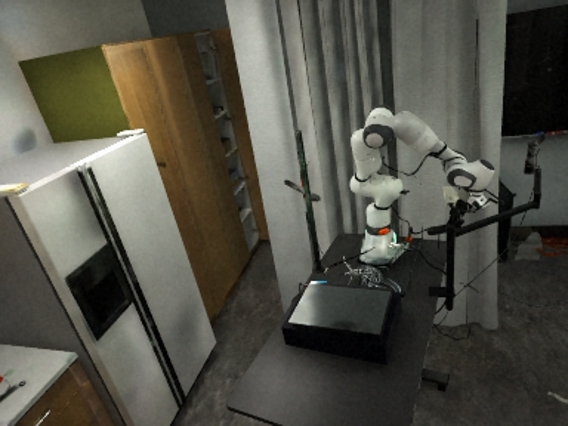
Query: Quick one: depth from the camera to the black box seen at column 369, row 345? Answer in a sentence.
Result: The distance between the lens and the black box seen at column 369, row 345 is 1.36 metres.
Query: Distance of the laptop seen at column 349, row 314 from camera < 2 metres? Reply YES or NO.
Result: YES
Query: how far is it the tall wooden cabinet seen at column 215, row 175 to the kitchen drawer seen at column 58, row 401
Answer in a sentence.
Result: Between the tall wooden cabinet seen at column 215, row 175 and the kitchen drawer seen at column 58, row 401, the distance is 1.89 metres.
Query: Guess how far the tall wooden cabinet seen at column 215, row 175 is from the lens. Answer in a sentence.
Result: Seen from the camera, the tall wooden cabinet seen at column 215, row 175 lies at a depth of 3.20 metres.
